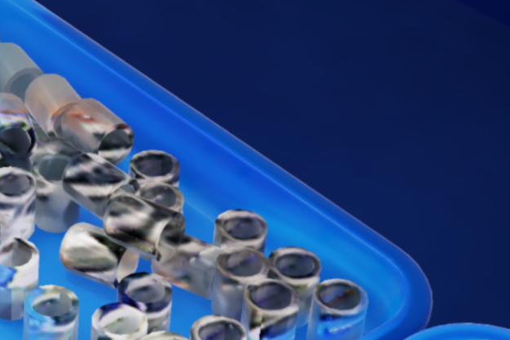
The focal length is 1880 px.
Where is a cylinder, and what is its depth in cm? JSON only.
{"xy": [50, 314], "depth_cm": 85.1}
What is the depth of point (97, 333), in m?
0.821
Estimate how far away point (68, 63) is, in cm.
99.8
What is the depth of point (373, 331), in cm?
82.4
